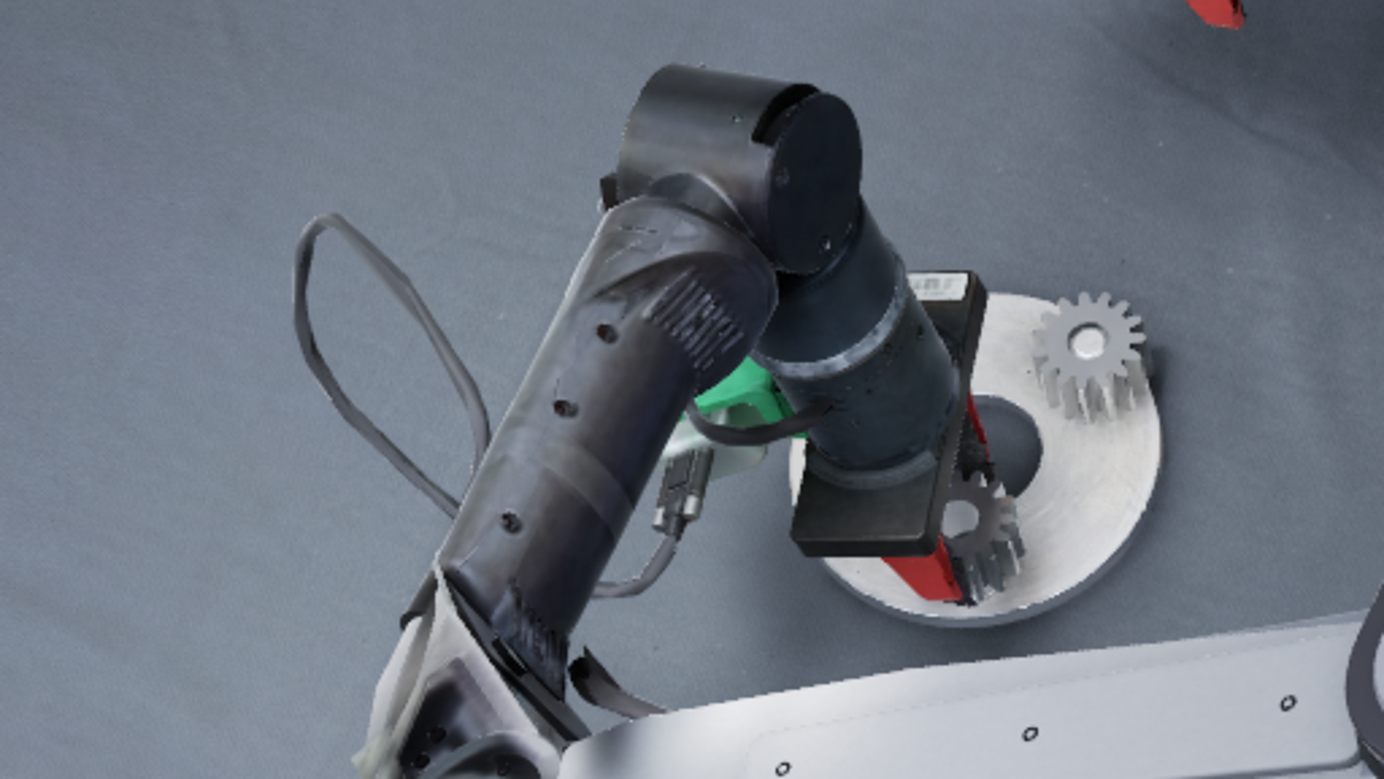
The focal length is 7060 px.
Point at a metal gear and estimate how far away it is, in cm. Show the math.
Location: (1058, 361)
Endpoints: (1078, 304), (1107, 419)
Size in pixels = √((1107 - 1078)² + (419 - 304)²) = 119 px
True size ≈ 4.3 cm
Depth = focal length × true size / size in pixels = 7060 × 4.3 / 119 = 255.1 cm
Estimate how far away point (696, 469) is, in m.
2.46
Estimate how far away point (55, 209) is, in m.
2.72
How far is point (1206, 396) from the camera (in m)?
2.59
